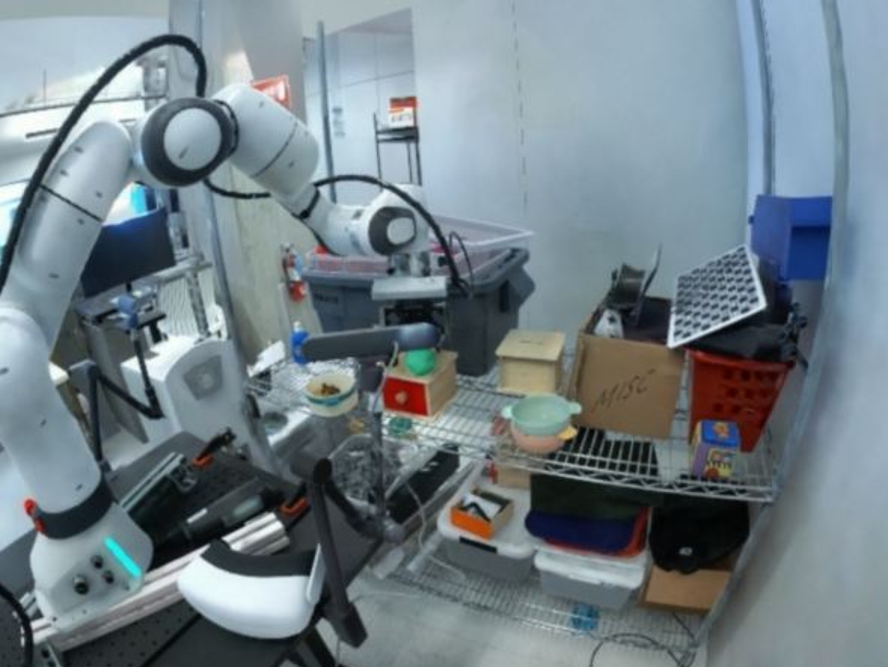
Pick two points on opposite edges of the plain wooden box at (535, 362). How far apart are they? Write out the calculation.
Actual size ≈ 15.5 cm
Edges: (499, 361), (562, 364)
Apparent size = √((562 - 499)² + (364 - 361)²) = 63 px
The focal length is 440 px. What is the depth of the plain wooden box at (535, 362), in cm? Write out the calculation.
Depth = focal length · actual size / apparent size = 440 · 15.5 / 63 = 108.3 cm
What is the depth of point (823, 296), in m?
0.50
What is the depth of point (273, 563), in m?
0.43
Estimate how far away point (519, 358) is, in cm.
101.7
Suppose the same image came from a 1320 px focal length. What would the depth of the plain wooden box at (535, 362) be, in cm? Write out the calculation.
Depth = focal length · actual size / apparent size = 1320 · 15.5 / 63 = 324.8 cm
